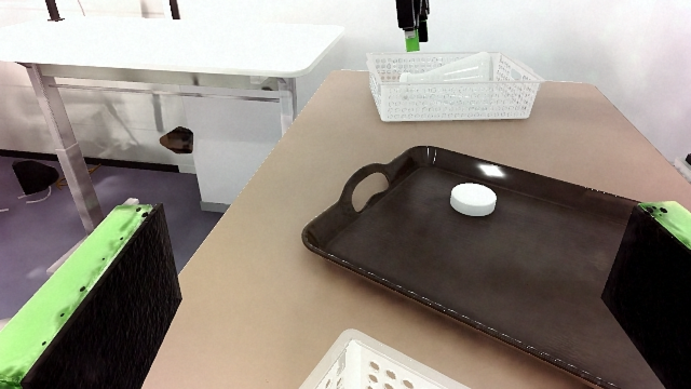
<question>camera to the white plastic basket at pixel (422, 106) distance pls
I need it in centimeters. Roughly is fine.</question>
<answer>77 centimeters</answer>
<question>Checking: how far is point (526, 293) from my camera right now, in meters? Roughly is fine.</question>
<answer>0.41 meters</answer>
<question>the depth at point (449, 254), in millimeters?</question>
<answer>460 millimeters</answer>
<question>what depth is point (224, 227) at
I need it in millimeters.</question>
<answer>511 millimeters</answer>
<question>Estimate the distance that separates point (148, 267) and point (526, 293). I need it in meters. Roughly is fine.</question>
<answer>0.40 meters</answer>
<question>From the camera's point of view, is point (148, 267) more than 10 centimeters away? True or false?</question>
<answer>False</answer>
